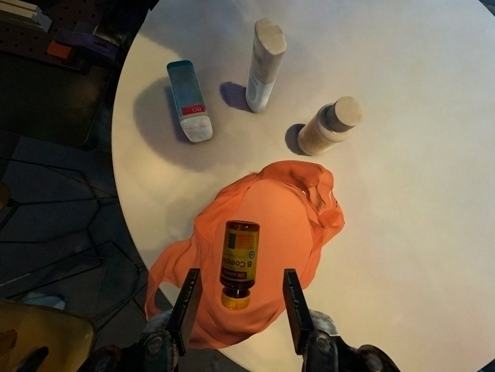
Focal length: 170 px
Is the white capped bottle at <323, 135> left or right of the gripper, and by how much?

Approximately 108 millimeters to the right.

Where does pixel <367, 245> sit, left or right, with respect to the gripper?

Right for pixel <367, 245>.

What's the fingertip-to-target distance if the target is pixel <249, 110>?

264 millimeters away.

Relative to where the hand is now, is pixel <133, 77> left or right?

Left.

How far in the gripper's pointing direction does the white capped bottle at <323, 135> lie beyond the fingertips?

146 millimeters or so.

